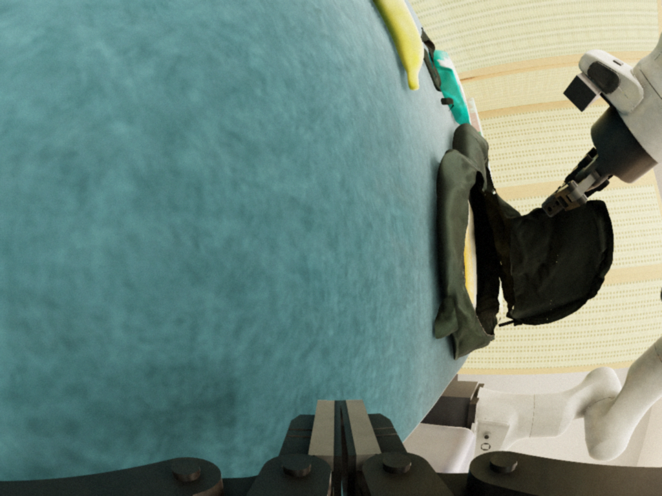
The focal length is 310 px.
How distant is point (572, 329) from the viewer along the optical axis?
1124 millimetres

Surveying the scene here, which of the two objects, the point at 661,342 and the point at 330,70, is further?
the point at 661,342

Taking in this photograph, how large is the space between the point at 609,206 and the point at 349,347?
1634mm

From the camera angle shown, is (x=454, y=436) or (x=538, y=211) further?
(x=454, y=436)

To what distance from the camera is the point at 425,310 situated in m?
0.283

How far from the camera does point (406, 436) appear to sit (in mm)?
230

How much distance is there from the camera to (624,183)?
1000mm

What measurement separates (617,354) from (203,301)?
178.6 centimetres

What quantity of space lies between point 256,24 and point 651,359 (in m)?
0.782

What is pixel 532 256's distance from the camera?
0.375 metres

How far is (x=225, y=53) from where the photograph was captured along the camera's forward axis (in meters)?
0.101

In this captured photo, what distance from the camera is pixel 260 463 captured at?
99 millimetres

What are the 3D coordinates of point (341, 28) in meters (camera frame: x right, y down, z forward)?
(0.008, -0.167, 0.191)

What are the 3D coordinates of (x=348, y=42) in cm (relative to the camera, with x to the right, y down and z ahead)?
(1.4, -15.9, 19.9)

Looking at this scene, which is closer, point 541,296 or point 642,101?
point 642,101

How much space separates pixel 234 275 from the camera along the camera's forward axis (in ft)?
0.334

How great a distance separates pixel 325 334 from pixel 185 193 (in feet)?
0.301
